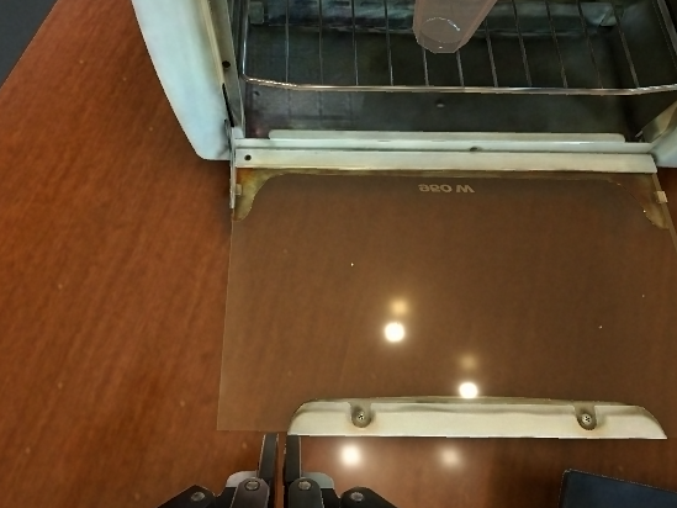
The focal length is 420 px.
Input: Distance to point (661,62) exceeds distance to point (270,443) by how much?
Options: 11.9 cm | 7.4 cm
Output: 11.9 cm
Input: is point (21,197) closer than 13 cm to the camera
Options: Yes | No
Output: No
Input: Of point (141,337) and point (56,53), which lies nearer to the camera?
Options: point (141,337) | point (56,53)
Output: point (141,337)
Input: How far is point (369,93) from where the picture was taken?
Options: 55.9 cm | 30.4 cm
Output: 30.4 cm
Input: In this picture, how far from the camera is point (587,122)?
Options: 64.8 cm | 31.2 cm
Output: 31.2 cm
